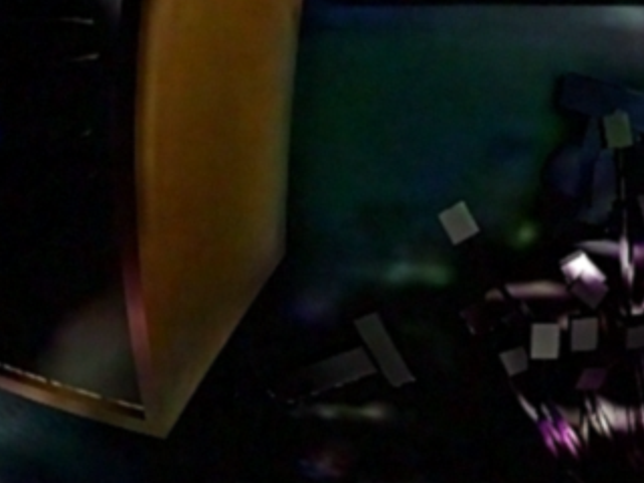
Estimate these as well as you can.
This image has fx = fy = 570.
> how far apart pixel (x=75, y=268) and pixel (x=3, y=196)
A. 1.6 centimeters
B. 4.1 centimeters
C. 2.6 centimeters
C.
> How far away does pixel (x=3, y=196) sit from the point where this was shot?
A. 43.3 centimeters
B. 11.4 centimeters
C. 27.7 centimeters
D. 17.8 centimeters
B.
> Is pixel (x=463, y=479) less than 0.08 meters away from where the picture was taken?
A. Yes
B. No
B.
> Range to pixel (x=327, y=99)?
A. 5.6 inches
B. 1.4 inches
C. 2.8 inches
A.
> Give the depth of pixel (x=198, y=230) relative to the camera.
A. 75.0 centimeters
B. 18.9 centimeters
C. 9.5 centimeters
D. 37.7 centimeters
C.
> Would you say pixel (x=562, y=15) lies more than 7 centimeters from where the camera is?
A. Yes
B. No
A.
